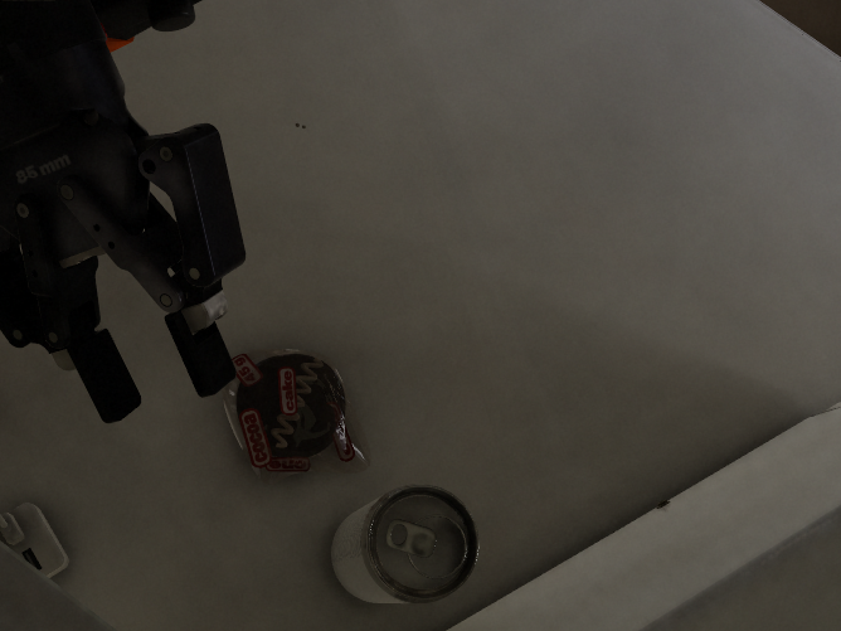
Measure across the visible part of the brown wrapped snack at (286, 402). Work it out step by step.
Physical size: about 7.7 cm
Opposite edges: (265, 349), (314, 470)
Size in pixels = sqrt((314 - 265)^2 + (470 - 349)^2) = 131 px
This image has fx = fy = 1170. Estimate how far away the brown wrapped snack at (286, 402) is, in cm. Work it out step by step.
Distance from the camera = focal length * physical size / size in pixels = 1170 * 7.7 / 131 = 68.8 cm
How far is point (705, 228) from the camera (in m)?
0.78
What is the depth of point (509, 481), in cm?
72.4
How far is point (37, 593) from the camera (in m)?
0.31
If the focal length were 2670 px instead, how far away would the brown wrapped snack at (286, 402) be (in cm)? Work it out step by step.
Distance from the camera = focal length * physical size / size in pixels = 2670 * 7.7 / 131 = 156.9 cm
